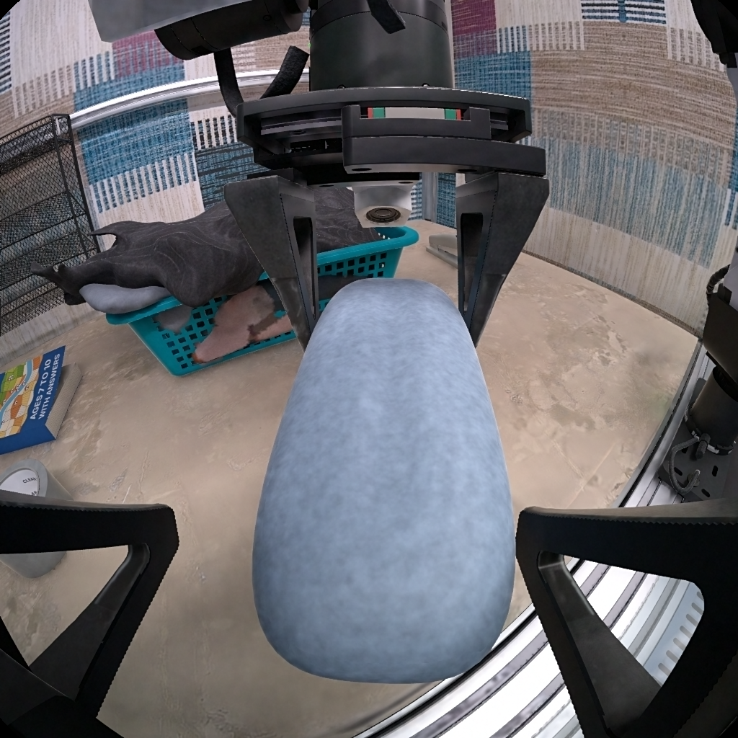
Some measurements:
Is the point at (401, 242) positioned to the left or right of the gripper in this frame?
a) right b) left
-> a
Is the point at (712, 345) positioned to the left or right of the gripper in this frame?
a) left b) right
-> b
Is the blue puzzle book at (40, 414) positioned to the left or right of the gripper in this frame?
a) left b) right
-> a
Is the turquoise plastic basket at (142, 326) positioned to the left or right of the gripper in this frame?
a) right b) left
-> b
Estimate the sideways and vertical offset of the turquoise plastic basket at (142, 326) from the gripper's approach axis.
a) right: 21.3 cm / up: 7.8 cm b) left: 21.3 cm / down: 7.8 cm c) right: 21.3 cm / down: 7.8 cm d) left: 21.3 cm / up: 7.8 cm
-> d
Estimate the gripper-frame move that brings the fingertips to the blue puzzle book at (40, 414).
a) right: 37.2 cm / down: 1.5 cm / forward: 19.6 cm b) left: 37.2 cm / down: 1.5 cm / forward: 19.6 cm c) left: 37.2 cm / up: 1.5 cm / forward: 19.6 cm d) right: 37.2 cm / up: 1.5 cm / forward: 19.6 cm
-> b
